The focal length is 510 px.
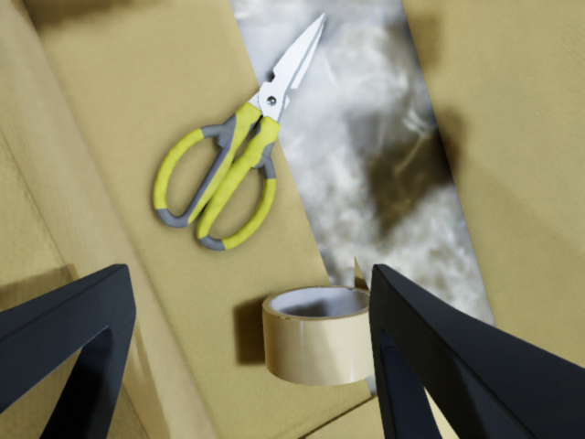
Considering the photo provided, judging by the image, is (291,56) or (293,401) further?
(293,401)

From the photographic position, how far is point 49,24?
355 mm

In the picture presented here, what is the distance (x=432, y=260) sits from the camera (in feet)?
1.554

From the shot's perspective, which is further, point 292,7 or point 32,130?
point 292,7

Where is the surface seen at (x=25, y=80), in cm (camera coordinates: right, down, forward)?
(-10.8, -5.6, 20.5)

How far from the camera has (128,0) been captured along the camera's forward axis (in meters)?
0.369

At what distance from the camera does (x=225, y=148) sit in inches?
15.33

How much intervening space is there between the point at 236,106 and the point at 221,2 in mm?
79

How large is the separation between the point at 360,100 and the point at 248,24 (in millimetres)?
112

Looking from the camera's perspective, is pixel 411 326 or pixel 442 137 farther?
pixel 442 137

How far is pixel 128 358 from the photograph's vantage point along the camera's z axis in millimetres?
170

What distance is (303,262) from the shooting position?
0.431m

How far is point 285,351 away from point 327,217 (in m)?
0.129

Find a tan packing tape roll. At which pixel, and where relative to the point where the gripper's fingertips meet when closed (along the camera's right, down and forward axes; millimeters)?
(327,351), offset (33, 75, 235)

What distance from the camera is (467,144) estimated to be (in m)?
0.428

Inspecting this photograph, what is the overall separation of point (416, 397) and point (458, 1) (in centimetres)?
35.1

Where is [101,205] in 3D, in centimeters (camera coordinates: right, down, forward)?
(-10.9, -0.8, 29.0)

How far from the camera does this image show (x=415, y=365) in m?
0.076
